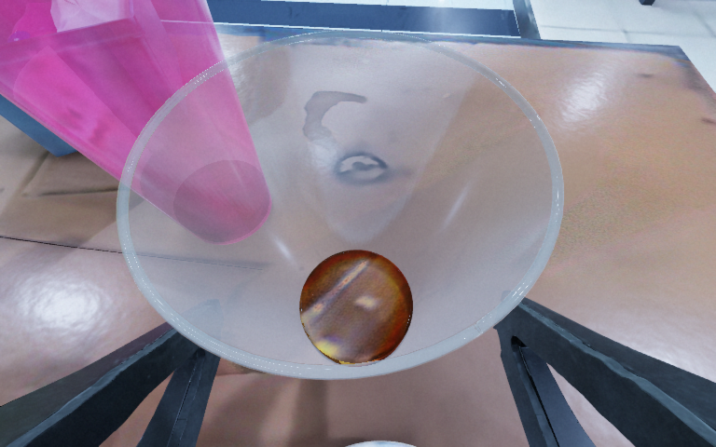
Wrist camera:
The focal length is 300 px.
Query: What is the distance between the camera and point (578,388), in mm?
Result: Its depth is about 61 mm.
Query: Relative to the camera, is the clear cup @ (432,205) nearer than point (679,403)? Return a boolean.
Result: False
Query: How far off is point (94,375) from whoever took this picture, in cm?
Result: Around 5.7 cm.
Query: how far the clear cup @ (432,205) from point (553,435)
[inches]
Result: It's about 2.9 in.
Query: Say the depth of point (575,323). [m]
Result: 0.071 m from the camera.
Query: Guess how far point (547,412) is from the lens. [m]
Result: I'd say 0.076 m.
